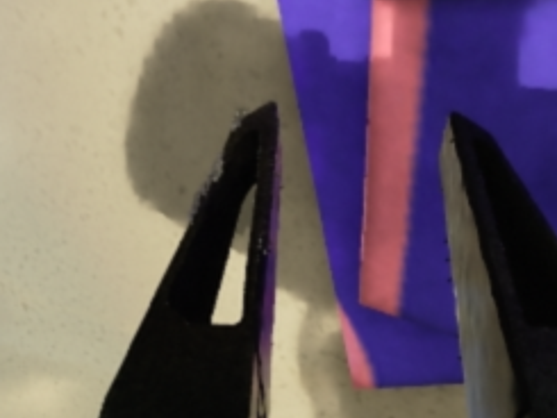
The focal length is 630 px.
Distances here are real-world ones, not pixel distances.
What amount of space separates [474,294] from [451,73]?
0.089m

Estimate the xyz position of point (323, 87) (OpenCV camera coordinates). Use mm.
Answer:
(13, -35, 184)

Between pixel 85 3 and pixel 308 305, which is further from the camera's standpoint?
pixel 308 305

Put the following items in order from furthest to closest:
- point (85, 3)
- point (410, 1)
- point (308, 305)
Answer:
point (308, 305) → point (85, 3) → point (410, 1)

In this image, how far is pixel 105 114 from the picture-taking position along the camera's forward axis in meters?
0.235

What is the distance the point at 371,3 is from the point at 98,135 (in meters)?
0.120

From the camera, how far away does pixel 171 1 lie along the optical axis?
0.202m

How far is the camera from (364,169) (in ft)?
0.625

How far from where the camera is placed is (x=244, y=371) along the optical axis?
0.231ft

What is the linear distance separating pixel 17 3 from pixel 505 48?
0.167m

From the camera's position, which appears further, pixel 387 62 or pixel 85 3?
pixel 85 3

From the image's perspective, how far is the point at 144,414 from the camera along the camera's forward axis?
0.067 m

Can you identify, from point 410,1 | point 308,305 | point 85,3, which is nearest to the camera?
point 410,1

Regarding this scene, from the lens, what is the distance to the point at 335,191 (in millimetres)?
199

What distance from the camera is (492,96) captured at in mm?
160

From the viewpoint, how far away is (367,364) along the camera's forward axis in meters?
0.227

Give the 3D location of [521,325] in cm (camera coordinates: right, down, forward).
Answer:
(2.9, 1.4, 7.4)

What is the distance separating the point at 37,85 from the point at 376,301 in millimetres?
148

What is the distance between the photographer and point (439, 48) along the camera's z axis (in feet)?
0.527

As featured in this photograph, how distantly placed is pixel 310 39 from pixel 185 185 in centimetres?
8.1

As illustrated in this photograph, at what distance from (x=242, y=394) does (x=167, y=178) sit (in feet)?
0.577

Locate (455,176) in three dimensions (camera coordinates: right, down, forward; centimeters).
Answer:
(2.9, -0.5, 10.3)
